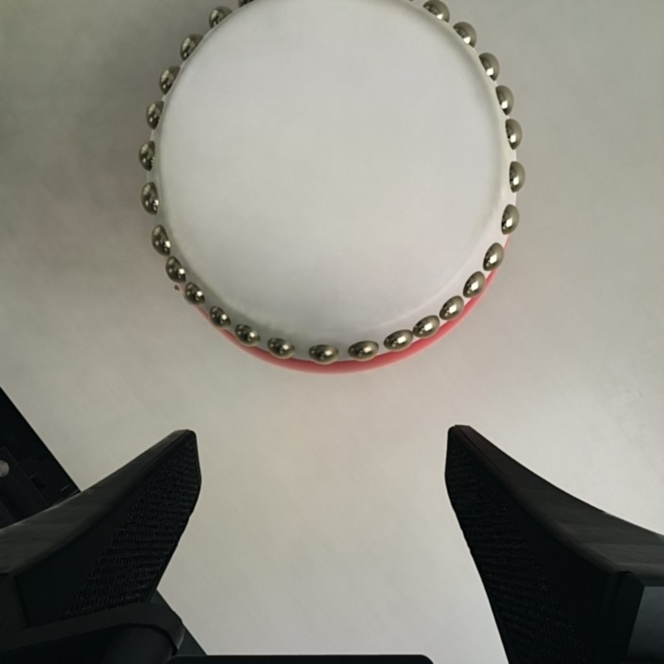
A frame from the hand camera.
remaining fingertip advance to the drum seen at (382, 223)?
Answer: 17 mm.
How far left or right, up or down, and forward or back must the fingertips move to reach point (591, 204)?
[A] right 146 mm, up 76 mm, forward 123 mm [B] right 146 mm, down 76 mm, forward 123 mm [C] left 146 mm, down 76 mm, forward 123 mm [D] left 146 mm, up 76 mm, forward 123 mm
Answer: A
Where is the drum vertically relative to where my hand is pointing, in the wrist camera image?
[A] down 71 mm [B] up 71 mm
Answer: B
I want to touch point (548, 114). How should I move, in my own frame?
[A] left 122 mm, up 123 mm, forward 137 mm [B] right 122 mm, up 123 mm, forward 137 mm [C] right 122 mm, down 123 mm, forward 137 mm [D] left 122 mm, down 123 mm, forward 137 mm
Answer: B
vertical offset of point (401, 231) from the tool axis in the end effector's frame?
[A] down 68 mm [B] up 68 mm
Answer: B
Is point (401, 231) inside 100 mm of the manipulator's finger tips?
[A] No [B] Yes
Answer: B
